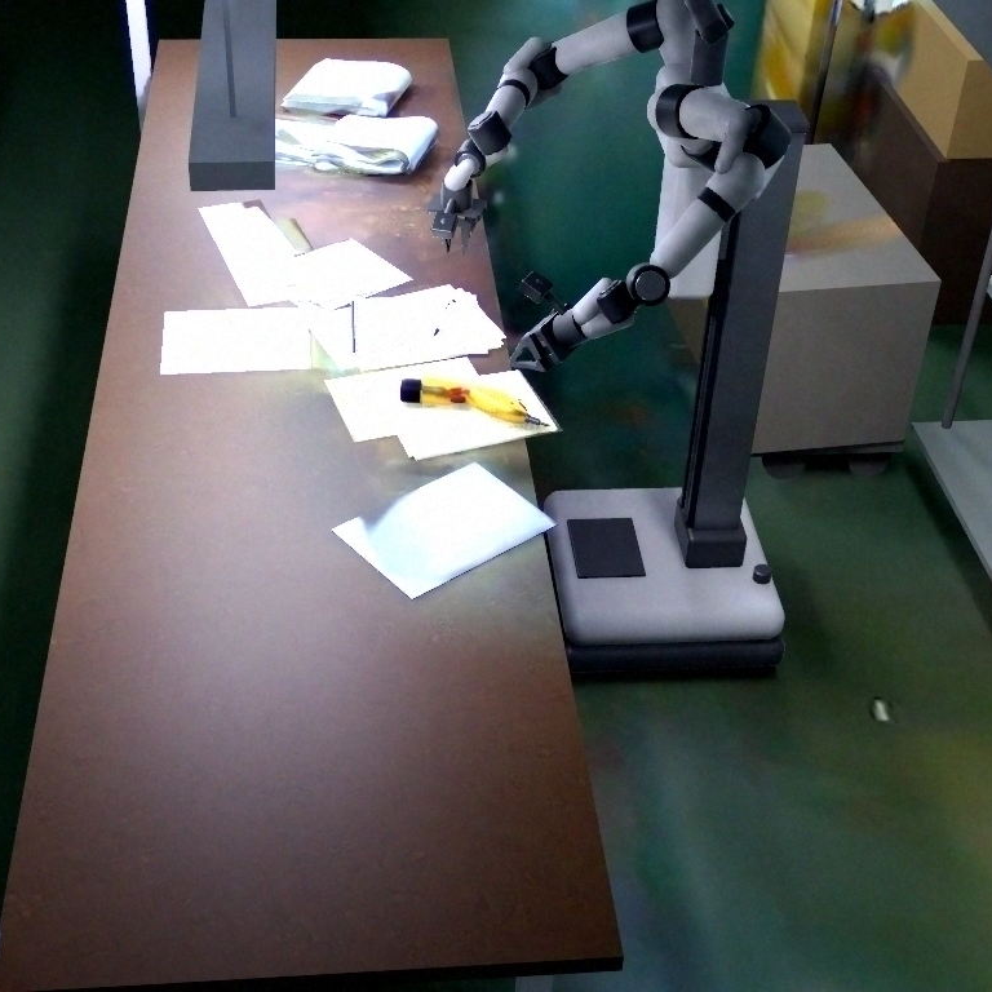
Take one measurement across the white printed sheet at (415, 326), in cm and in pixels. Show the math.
Actual span ≈ 24.7 cm
Edge pixels: (351, 328), (481, 324)
Span in pixels = √((481 - 351)² + (328 - 324)²) = 130 px
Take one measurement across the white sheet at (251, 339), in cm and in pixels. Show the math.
Actual span ≈ 26.9 cm
Edge pixels: (162, 343), (308, 337)
Span in pixels = √((308 - 162)² + (343 - 337)²) = 146 px
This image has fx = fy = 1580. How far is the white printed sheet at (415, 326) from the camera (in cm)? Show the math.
Depth = focal length × actual span / span in pixels = 1580 × 24.7 / 130 = 300.2 cm
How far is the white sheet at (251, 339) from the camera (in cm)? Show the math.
Depth = focal length × actual span / span in pixels = 1580 × 26.9 / 146 = 291.1 cm
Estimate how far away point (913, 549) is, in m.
3.829
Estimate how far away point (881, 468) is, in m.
4.045
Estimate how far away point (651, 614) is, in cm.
332.9
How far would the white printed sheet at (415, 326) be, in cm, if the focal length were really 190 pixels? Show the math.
Depth = focal length × actual span / span in pixels = 190 × 24.7 / 130 = 36.1 cm
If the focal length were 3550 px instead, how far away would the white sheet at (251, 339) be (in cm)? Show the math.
Depth = focal length × actual span / span in pixels = 3550 × 26.9 / 146 = 654.1 cm
